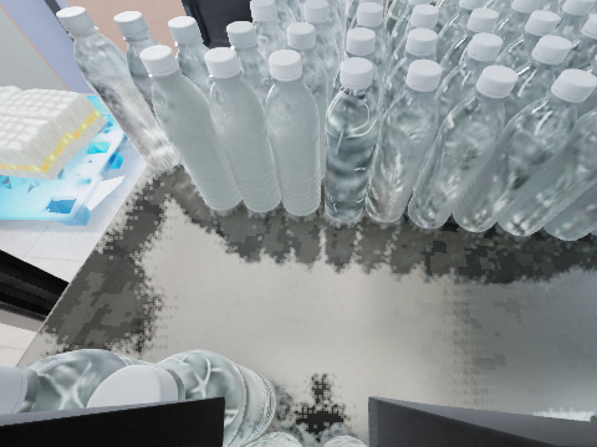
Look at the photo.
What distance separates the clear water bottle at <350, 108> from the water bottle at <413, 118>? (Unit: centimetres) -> 6.0
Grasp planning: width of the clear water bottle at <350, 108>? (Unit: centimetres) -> 5.3
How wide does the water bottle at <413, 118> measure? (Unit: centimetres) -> 5.4
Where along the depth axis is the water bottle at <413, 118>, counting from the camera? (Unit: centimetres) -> 26.0
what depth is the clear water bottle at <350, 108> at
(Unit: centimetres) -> 25.7
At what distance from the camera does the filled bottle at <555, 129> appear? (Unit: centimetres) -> 25.2
